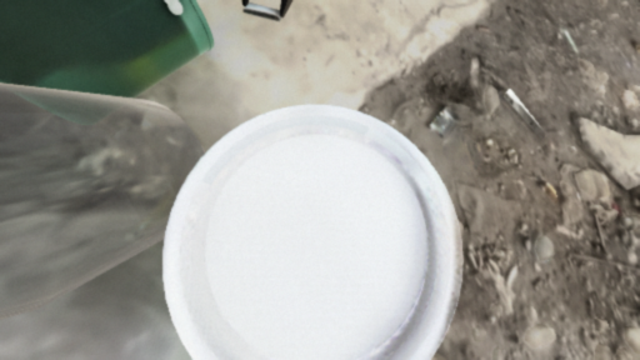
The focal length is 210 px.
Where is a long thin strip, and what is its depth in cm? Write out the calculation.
Pixel: (521, 110)
Edge pixels: (506, 91), (543, 138)
Size in the image = sqrt((543 - 506)^2 + (138 - 91)^2) = 60 px
Physical size ≈ 12.6 cm
Depth = focal length * physical size / size in the image = 210 * 12.6 / 60 = 44.1 cm
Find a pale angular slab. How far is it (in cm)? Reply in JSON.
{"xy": [604, 149], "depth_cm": 45.6}
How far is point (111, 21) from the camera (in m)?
0.224
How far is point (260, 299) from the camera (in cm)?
14.5
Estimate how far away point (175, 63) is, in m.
0.299
